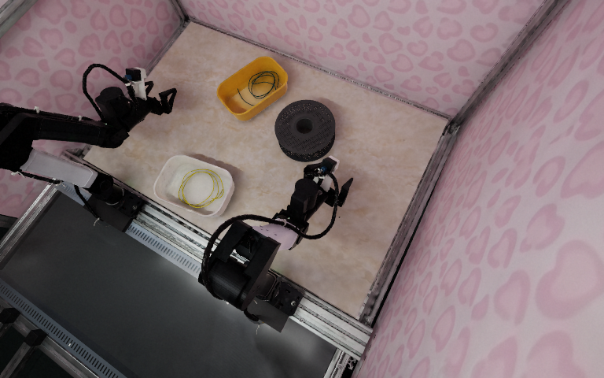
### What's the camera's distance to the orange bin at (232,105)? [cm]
109.0 cm.

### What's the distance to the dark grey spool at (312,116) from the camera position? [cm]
96.8 cm.

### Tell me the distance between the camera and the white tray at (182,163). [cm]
101.3 cm.

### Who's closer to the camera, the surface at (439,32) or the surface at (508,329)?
The surface at (508,329).

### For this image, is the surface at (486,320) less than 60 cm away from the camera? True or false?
True.

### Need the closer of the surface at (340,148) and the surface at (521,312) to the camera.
The surface at (521,312).

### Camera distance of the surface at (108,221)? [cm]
98.0 cm.

